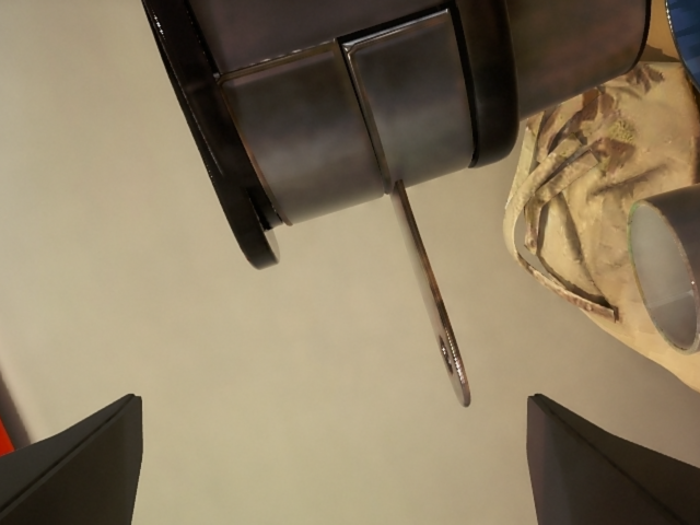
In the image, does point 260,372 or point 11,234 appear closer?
point 11,234

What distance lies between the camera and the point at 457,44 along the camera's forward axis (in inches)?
7.16

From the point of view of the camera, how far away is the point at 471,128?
201 millimetres

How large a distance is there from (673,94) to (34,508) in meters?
0.648

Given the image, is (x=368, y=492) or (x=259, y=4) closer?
(x=259, y=4)

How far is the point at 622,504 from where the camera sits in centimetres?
11.7

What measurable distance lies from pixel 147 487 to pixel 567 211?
52.7 centimetres

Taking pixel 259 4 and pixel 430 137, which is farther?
pixel 430 137

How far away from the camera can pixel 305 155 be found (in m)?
0.189

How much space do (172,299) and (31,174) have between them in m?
0.181

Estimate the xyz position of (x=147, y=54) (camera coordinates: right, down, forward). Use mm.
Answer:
(-189, -194, 823)

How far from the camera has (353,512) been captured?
982mm

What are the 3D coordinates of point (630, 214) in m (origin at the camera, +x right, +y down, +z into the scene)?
(0.163, -0.028, 0.518)

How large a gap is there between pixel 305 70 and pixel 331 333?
0.751m

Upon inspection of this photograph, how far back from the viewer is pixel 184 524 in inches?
38.05

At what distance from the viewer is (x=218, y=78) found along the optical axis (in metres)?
0.175

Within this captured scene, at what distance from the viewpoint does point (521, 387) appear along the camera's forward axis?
95.8 centimetres

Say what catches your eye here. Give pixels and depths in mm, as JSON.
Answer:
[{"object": "long flat handle", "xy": [400, 212], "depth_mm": 214}]
